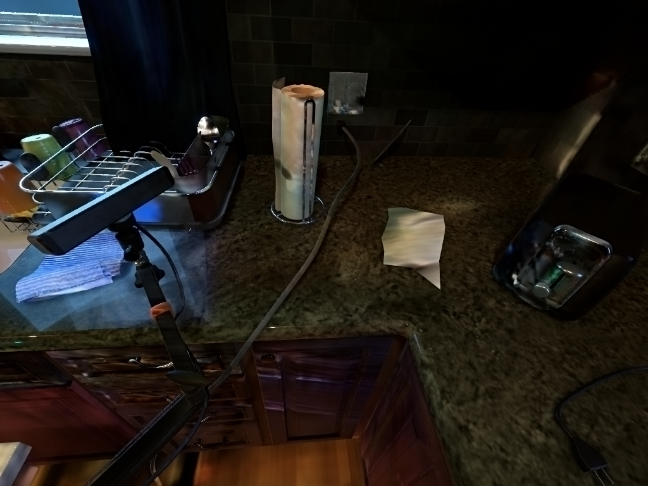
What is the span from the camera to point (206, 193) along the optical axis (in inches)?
23.32

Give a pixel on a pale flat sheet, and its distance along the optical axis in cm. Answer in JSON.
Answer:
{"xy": [420, 246], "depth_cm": 66.1}

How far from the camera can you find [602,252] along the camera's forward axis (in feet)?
1.481

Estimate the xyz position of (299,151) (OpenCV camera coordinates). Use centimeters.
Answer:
(-4.9, -18.1, 59.5)

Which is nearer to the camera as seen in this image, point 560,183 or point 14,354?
point 14,354

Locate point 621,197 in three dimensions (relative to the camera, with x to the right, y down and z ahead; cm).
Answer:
(54.8, -8.3, 55.5)

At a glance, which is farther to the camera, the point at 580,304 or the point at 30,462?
the point at 30,462

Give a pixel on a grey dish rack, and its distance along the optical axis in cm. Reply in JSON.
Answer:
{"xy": [102, 180], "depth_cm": 75.7}

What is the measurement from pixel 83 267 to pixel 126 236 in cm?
21.5

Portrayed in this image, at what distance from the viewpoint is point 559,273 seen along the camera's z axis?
0.498m

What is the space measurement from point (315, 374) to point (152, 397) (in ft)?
1.260

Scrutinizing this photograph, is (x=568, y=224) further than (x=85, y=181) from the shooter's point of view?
No

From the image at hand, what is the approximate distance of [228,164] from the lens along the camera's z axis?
72.5cm

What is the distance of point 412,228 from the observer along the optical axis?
706mm

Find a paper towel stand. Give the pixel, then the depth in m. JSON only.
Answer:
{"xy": [302, 223], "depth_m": 0.709}

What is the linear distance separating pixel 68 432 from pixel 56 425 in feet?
0.188

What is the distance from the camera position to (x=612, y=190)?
572 millimetres

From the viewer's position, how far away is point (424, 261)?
0.631m

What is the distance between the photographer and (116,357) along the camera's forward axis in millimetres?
548

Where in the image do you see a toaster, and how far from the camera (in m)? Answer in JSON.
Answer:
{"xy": [583, 264], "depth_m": 0.472}

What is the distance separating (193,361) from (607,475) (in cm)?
52.6
